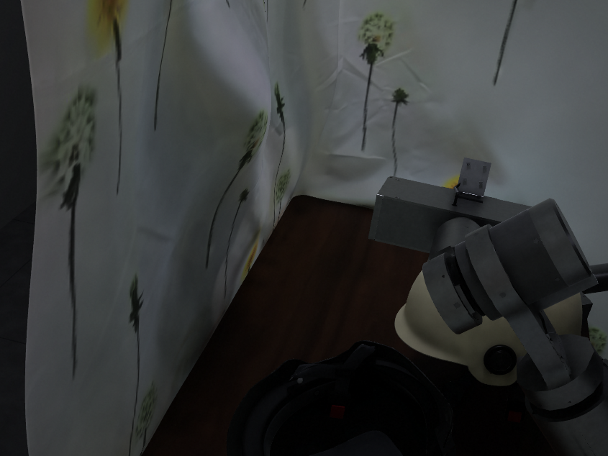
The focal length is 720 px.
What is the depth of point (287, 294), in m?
1.23
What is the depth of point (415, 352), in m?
1.14
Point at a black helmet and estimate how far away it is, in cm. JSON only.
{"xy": [368, 443], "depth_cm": 90.5}
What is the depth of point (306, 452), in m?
0.89
